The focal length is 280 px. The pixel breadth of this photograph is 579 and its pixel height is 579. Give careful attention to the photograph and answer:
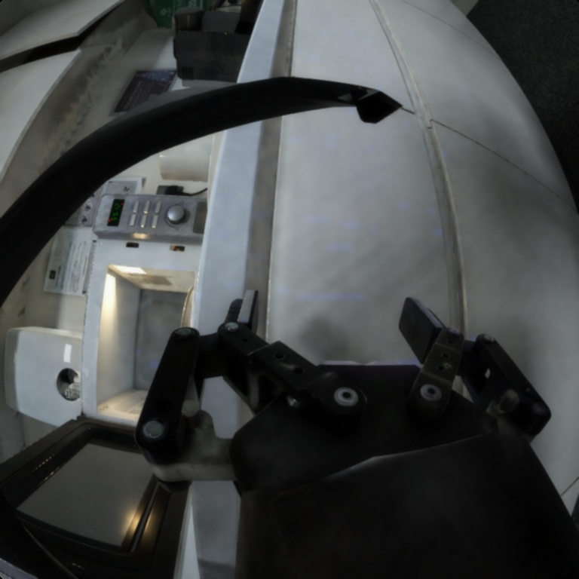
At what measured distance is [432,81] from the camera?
32.3 cm

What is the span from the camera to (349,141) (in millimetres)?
249

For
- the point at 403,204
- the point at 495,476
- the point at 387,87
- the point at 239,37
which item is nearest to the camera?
the point at 495,476

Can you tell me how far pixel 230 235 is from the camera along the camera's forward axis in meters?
0.202

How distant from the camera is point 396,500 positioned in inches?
1.12

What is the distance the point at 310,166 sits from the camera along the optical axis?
0.761ft

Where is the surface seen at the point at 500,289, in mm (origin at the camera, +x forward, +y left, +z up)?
(260, -242, 0)

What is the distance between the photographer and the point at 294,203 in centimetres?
22.1

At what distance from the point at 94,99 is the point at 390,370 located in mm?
1338

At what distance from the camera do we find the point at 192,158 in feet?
1.127

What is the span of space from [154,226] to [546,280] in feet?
2.124

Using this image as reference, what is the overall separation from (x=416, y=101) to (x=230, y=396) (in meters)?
0.449

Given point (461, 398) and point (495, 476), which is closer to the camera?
point (495, 476)

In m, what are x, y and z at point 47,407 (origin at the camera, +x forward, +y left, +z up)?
(0.475, 0.606, -0.296)

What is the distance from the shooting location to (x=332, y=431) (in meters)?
0.067

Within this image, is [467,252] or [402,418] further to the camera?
[467,252]

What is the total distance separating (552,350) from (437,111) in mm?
381

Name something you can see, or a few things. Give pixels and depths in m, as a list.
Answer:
- cabinet door (428,46): 0.366 m
